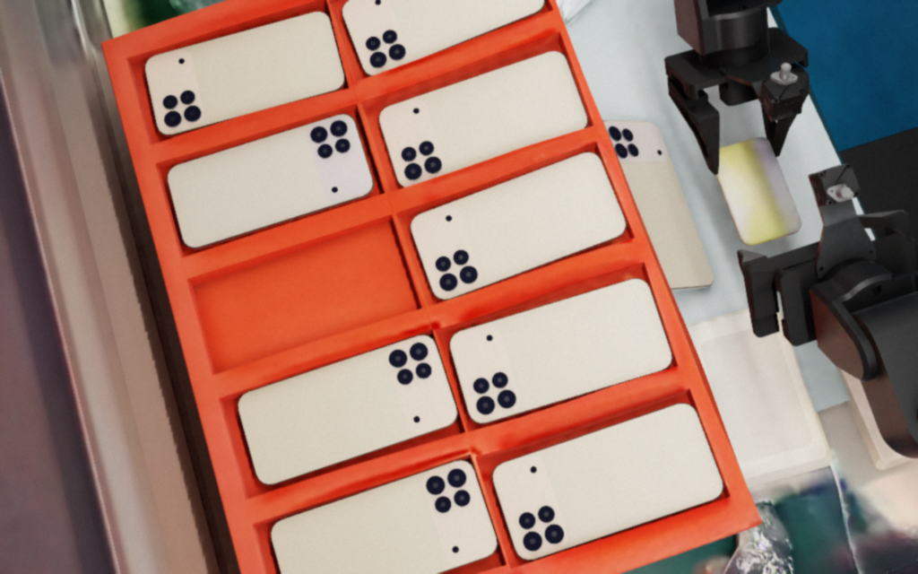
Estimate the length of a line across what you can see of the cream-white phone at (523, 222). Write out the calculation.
Physical size ≈ 16.8 cm
Endpoints: (421, 261), (613, 190)
Apparent size = √((613 - 421)² + (261 - 190)²) = 205 px
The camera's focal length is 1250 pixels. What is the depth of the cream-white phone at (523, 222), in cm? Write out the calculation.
Distance = focal length · physical size / apparent size = 1250 · 16.8 / 205 = 102.4 cm
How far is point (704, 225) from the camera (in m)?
1.15
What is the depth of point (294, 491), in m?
0.97
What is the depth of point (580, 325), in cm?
99.3
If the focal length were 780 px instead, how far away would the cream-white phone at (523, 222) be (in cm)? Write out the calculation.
Distance = focal length · physical size / apparent size = 780 · 16.8 / 205 = 63.9 cm
